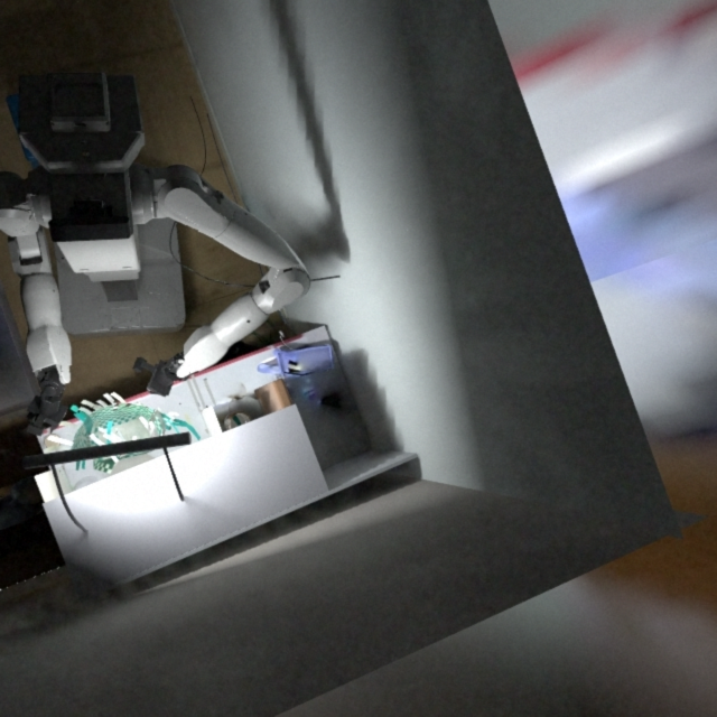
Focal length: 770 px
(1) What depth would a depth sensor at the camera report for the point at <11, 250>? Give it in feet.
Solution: 7.5 ft
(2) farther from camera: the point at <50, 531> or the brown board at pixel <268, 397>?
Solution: The point at <50, 531>
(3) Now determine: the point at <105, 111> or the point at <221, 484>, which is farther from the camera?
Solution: The point at <221, 484>
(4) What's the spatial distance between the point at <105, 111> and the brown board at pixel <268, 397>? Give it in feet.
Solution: 3.5 ft
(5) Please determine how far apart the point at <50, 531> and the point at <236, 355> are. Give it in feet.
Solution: 3.5 ft
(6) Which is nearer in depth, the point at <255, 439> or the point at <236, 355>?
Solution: The point at <255, 439>
